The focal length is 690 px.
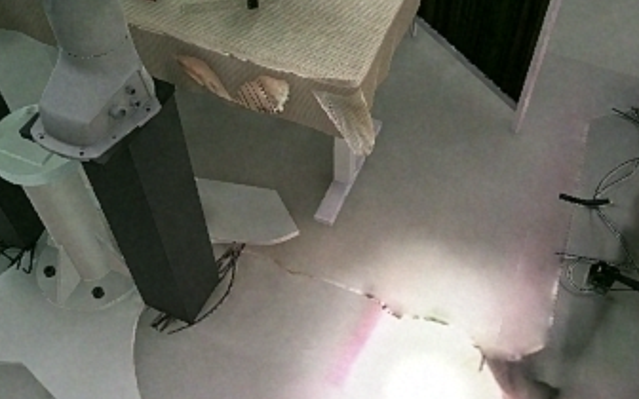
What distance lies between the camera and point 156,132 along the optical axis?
1.297 metres

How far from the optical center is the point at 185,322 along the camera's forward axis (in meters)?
1.813

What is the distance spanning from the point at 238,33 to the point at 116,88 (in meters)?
0.305

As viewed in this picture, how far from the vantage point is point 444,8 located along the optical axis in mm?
2199

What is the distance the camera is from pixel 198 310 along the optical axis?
182.1 centimetres

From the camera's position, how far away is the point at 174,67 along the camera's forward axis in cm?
143.6

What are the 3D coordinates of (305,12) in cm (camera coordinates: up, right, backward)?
(38.3, -2.9, -139.5)

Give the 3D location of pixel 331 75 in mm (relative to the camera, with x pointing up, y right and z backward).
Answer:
(235, 24, -1290)

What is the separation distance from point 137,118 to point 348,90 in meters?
0.377

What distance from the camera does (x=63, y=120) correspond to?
1.140m

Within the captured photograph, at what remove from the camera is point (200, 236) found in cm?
165.8

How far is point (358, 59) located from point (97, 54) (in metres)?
0.471

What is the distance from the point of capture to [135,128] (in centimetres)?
120.0

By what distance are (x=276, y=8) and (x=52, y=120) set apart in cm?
49.8

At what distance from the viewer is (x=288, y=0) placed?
4.644ft

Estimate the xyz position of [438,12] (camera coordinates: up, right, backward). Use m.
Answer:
(0.622, 0.394, -2.236)
